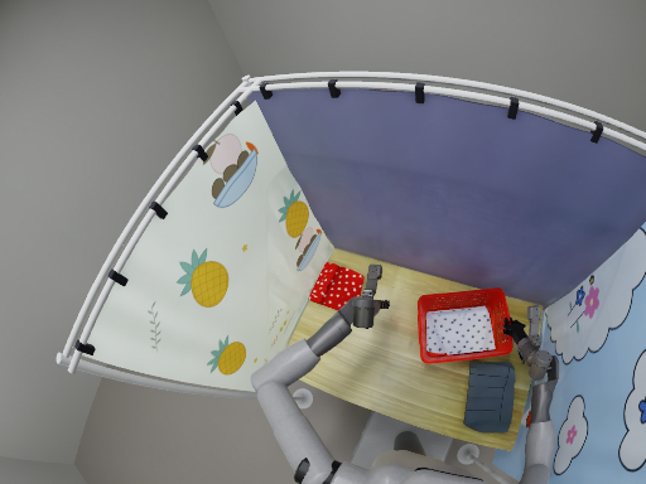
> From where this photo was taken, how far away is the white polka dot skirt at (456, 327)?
989 mm
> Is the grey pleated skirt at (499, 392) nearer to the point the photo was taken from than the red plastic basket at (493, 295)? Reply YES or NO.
YES
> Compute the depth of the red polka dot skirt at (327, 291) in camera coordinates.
1211 mm
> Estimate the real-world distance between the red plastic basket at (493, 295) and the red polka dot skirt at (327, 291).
687 mm
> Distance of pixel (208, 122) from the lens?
612 mm
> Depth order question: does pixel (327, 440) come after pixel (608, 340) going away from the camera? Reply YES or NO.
YES
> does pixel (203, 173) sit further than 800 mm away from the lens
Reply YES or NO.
NO
